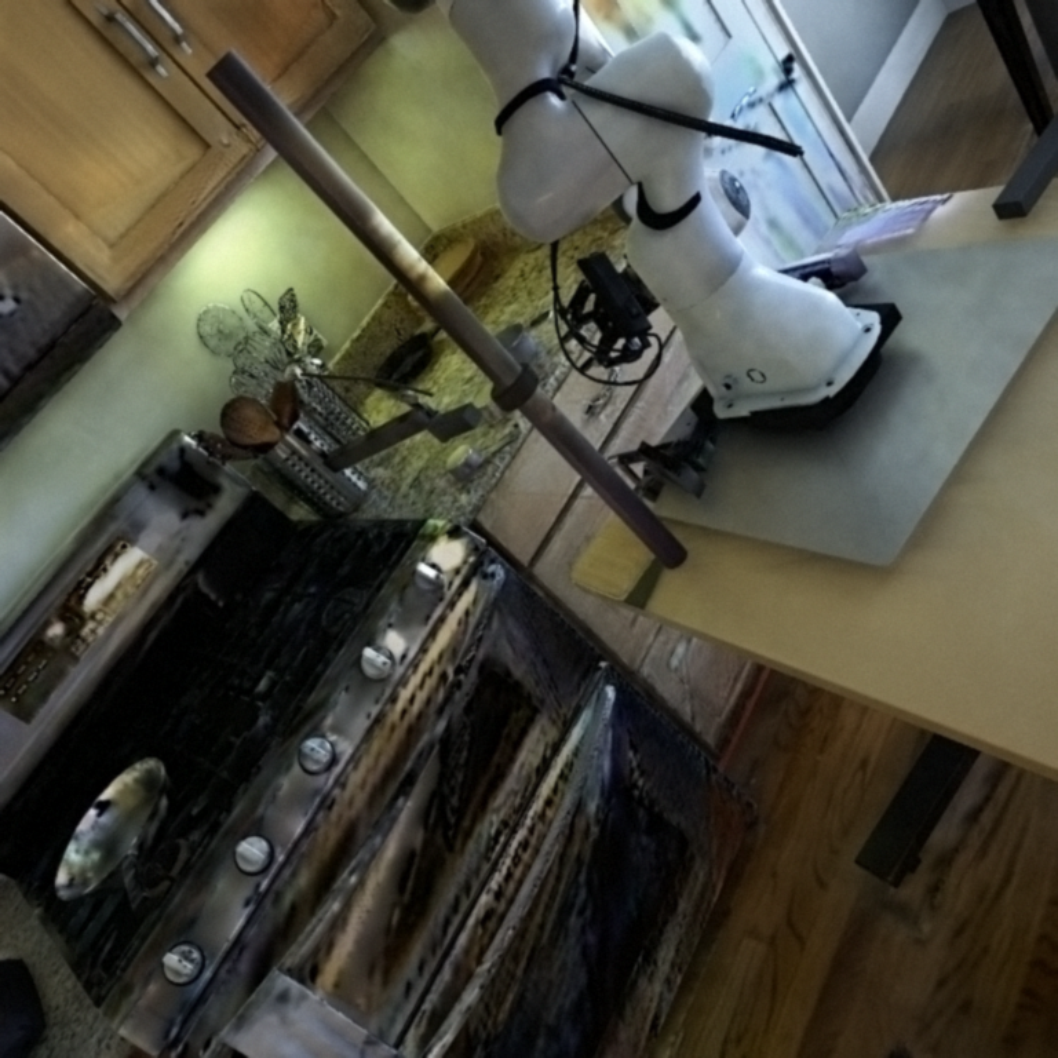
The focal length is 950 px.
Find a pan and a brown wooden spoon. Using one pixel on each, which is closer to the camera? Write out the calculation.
Pan: pixel (119, 817), depth ≈ 139.1 cm
Brown wooden spoon: pixel (250, 413), depth ≈ 165.7 cm
Depths: 139.1 < 165.7
Closer: pan
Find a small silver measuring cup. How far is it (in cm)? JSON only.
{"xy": [456, 463], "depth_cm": 147.5}
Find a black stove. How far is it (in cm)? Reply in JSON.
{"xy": [411, 531], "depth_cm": 143.9}
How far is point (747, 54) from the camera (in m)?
1.895
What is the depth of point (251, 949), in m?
1.181
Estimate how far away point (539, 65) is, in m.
0.963
